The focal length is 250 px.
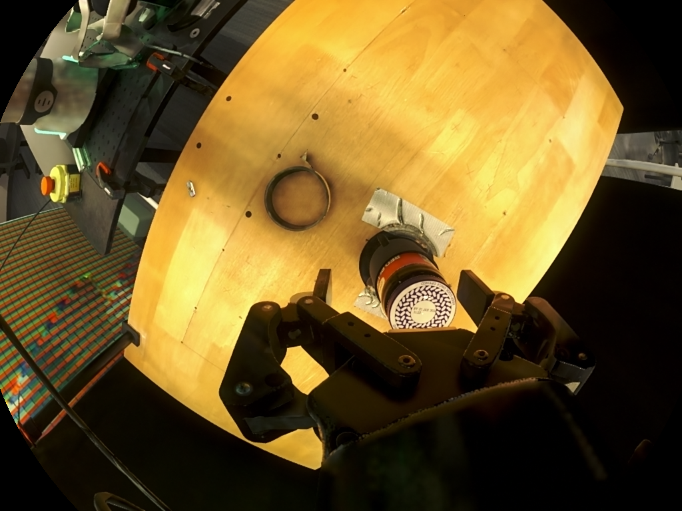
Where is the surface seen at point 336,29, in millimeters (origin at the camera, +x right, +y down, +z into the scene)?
(-7, -313, 251)

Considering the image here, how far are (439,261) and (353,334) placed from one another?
0.952 feet

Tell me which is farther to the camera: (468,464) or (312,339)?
(312,339)

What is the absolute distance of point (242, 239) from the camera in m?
0.34

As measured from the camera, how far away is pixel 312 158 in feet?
1.01

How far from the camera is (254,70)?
0.889 ft

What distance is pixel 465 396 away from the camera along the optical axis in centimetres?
3.7

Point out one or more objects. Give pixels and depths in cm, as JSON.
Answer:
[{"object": "tape roll", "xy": [268, 201], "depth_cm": 30.7}, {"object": "black holder", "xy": [389, 243], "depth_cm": 31.4}, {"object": "yellow stop box", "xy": [69, 189], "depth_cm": 29.8}]

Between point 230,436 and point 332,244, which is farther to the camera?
point 230,436

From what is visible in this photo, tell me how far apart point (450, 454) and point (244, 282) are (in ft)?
1.21

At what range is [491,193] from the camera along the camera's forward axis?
0.31 metres

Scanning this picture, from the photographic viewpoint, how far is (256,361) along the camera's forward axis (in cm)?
7.6

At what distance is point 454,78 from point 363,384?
14.85 inches

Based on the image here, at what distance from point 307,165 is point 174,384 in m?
0.56

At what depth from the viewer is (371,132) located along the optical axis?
295 millimetres

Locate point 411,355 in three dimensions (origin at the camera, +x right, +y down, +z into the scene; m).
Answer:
(0.023, 0.032, 0.074)

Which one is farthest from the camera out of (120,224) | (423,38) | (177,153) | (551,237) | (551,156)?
(120,224)

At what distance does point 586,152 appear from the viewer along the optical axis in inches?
10.73
